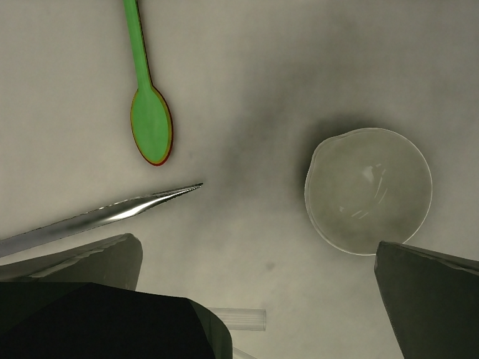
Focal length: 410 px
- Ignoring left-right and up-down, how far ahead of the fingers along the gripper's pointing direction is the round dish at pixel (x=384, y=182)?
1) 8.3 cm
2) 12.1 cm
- 1) 8.3 cm
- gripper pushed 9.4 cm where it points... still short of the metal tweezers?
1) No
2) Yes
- 1) No
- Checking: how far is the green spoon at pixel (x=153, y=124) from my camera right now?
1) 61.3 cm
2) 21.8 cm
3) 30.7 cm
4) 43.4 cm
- 2) 21.8 cm
